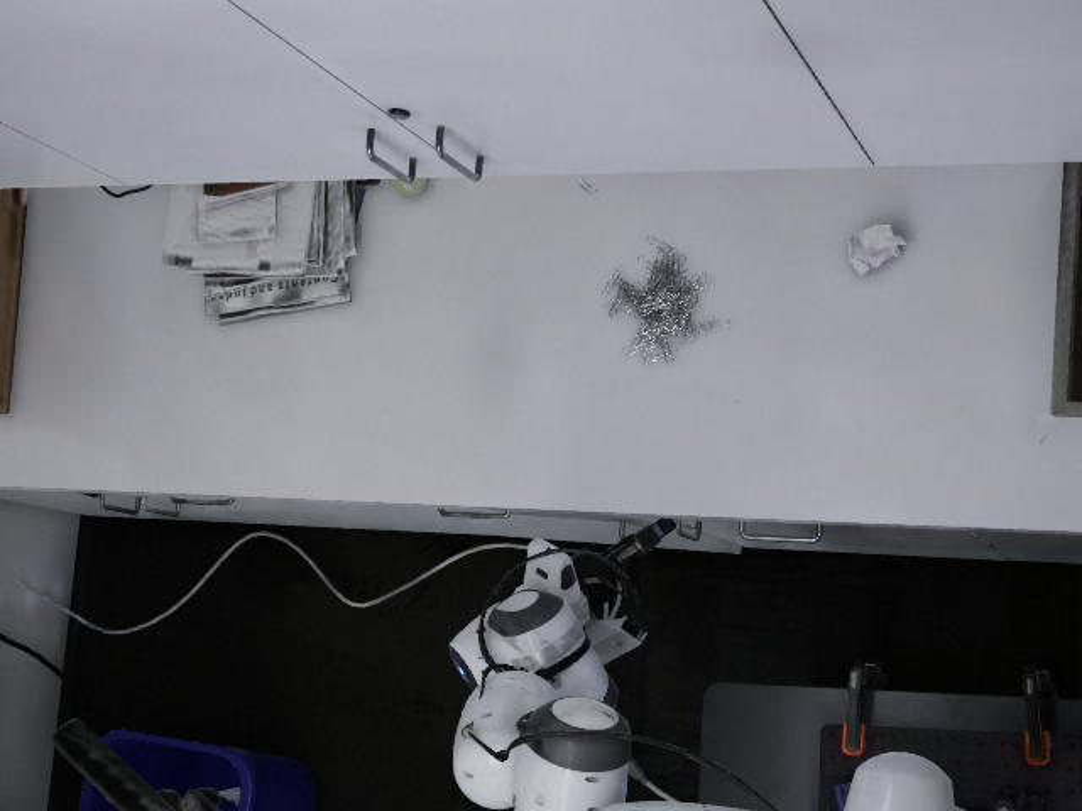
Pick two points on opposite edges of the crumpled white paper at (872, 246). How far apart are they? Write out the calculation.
Actual size ≈ 6.2 cm
Endpoints: (848, 259), (894, 236)
Apparent size = sqrt((894 - 848)^2 + (259 - 236)^2) = 51 px
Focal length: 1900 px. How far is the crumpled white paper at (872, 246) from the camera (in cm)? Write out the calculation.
Depth = focal length * actual size / apparent size = 1900 * 6.2 / 51 = 231.0 cm
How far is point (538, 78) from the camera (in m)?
1.66
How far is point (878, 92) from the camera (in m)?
1.62
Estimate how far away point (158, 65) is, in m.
1.70
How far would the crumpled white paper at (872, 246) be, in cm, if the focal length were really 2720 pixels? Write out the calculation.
Depth = focal length * actual size / apparent size = 2720 * 6.2 / 51 = 330.7 cm
